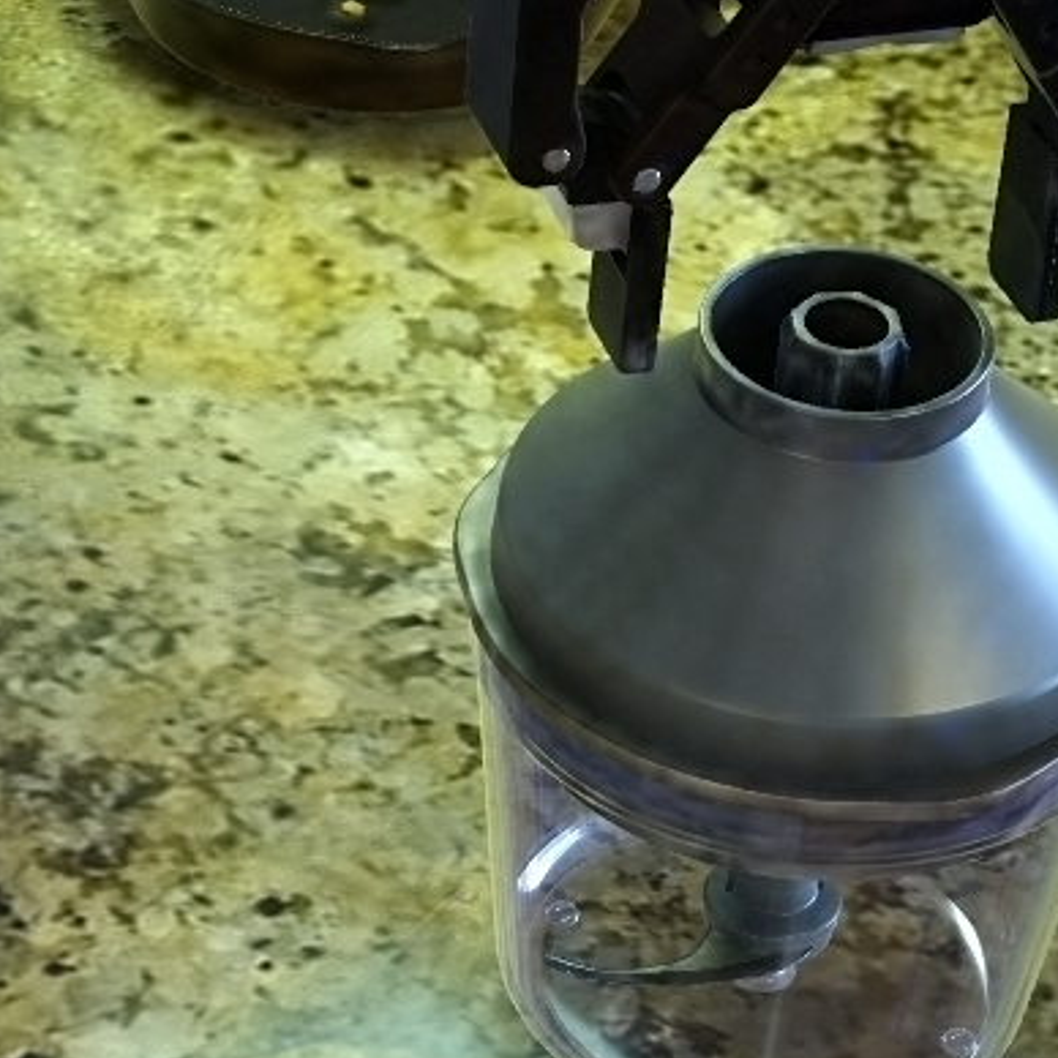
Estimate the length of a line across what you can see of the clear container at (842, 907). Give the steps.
Actual span ≈ 11.2 cm
Opposite edges: (490, 866), (1054, 932)
Apparent span = √((1054 − 490)² + (932 − 866)²) = 568 px
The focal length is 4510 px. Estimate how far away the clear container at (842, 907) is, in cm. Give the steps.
Depth = focal length × actual span / apparent span = 4510 × 11.2 / 568 = 88.9 cm
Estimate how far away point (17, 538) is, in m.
1.057
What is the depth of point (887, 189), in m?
1.198
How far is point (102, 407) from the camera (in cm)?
110.1
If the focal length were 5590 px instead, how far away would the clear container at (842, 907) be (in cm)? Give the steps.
Depth = focal length × actual span / apparent span = 5590 × 11.2 / 568 = 110.2 cm
